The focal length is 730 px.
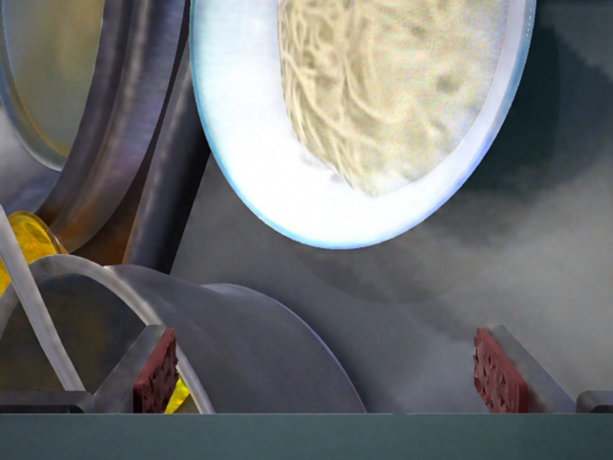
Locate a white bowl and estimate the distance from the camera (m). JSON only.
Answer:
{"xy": [326, 210], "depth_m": 0.419}

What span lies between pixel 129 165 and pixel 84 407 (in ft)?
1.982

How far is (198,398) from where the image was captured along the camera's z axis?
379mm

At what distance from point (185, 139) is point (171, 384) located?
423mm

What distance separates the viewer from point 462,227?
0.428m

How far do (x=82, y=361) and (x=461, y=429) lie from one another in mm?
582

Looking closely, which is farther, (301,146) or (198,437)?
(301,146)

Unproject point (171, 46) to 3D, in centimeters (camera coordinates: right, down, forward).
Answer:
(-12.0, -16.3, 65.4)

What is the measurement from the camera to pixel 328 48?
0.408 m

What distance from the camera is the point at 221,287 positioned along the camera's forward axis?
55.2cm

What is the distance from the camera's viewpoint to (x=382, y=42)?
0.377 meters

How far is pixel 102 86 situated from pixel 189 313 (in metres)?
0.296

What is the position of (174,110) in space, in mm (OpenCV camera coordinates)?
(-103, -94, 577)

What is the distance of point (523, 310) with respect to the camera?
403 mm

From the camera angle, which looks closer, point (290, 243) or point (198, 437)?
point (198, 437)

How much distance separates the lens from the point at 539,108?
0.387 meters

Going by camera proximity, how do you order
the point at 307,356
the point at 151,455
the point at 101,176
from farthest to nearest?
the point at 101,176 → the point at 307,356 → the point at 151,455

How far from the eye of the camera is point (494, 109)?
322mm
